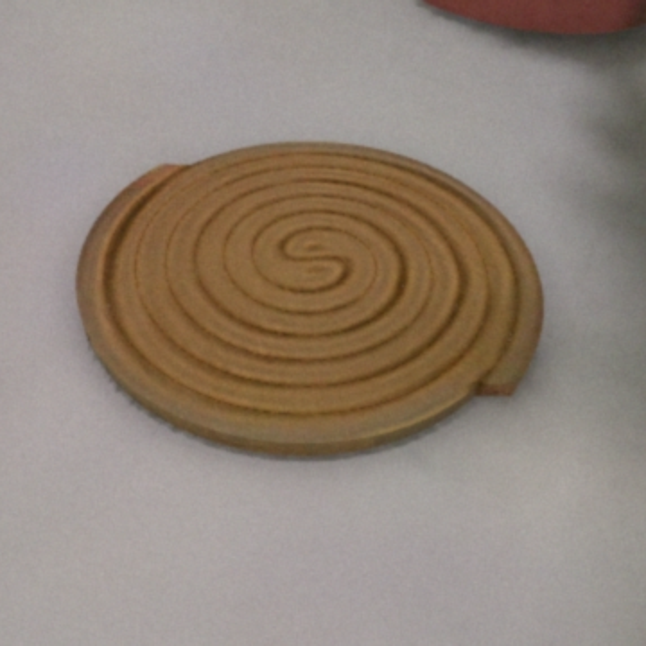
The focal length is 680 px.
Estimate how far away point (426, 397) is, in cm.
15.1
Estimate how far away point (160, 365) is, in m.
0.15
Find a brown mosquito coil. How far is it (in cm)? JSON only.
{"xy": [255, 366], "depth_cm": 15.3}
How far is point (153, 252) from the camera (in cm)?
17.8
